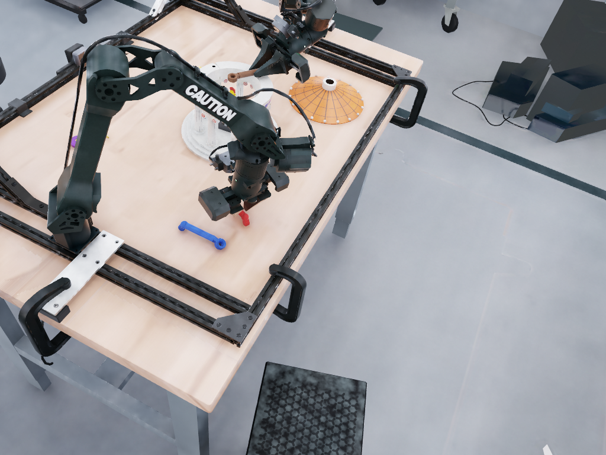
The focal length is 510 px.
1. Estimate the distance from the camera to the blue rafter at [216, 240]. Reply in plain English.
Approximately 40.3 inches.
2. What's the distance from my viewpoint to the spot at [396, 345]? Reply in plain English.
74.3 inches.
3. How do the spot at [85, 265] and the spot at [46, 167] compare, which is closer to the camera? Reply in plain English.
Pretty sure it's the spot at [85, 265].
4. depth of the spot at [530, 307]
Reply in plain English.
Maybe 81.8 inches.
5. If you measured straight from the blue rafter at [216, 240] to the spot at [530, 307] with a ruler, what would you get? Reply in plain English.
About 60.9 inches, straight-line.
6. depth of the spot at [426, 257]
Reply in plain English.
The spot at [426, 257] sits about 85.6 inches away.
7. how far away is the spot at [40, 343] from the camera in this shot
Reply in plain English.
The spot at [40, 343] sits about 36.3 inches away.
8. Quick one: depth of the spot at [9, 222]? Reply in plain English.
38.8 inches or so.
